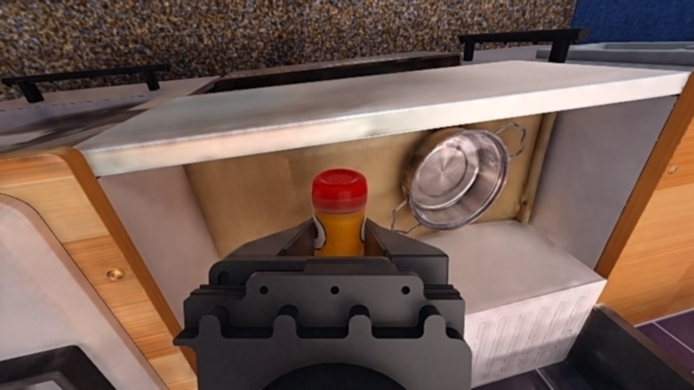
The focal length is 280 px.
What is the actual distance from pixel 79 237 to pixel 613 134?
1.102 feet

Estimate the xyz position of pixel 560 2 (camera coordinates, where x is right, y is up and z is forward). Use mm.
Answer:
(492, 444, 639)

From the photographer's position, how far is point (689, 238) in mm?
230

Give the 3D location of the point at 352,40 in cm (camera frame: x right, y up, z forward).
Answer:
(1.2, 32.6, 58.3)

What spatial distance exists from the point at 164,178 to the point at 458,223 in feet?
0.809

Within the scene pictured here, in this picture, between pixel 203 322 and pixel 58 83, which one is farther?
pixel 58 83

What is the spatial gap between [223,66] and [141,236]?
1.684 ft

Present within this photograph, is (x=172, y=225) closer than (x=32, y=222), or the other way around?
(x=32, y=222)

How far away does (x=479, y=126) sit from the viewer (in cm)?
25.6

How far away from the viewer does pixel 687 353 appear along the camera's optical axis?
25.8 centimetres

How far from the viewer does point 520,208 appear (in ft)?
0.975

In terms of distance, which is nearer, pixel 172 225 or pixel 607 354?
pixel 172 225

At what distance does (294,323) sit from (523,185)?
29.9 cm

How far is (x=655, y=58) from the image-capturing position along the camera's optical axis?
265 millimetres

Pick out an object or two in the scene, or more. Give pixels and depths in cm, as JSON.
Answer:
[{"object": "silver metal container", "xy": [441, 197], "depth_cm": 28.0}]

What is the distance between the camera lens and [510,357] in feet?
0.849

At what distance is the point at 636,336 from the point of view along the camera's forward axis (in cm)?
22.0

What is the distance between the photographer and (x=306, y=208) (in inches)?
9.76
